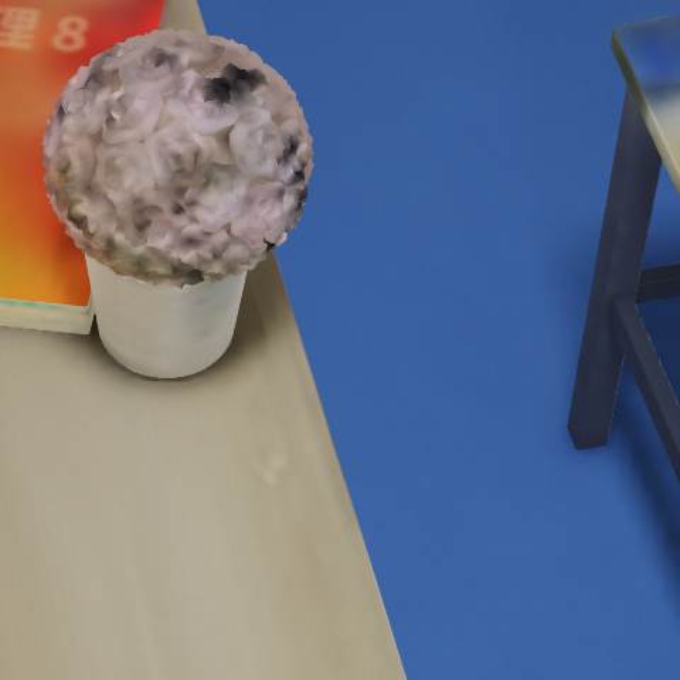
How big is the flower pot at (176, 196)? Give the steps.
Actual size ≈ 11.4 cm
Edge pixels: (72, 239), (312, 149)
Size in the image = sqrt((312 - 72)^2 + (239 - 149)^2) = 256 px
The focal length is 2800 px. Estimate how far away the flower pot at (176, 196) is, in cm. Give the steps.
Distance from the camera = focal length * actual size / size in the image = 2800 * 11.4 / 256 = 124.7 cm
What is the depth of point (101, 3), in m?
1.458
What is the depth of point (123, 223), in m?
1.216
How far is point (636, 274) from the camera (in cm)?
203.3
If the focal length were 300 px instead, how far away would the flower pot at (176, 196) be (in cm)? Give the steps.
Distance from the camera = focal length * actual size / size in the image = 300 * 11.4 / 256 = 13.4 cm
